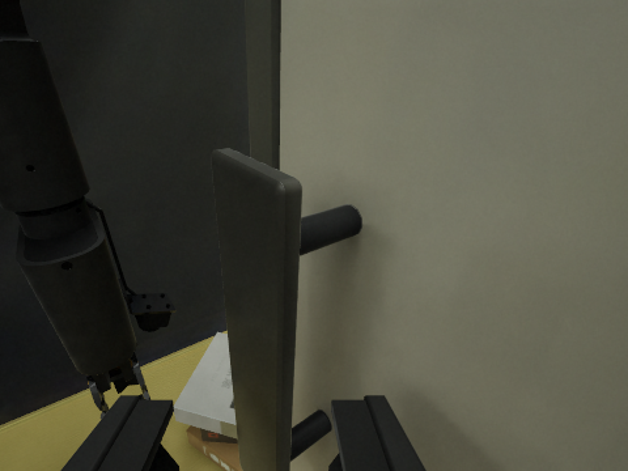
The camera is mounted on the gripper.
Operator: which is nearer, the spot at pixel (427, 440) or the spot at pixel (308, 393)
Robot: The spot at pixel (427, 440) sits closer.
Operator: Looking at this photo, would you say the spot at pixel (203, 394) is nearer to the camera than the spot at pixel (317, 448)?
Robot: no
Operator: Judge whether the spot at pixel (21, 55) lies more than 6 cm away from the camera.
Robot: yes
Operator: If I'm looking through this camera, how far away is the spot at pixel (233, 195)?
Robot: Estimated at 6.8 cm.
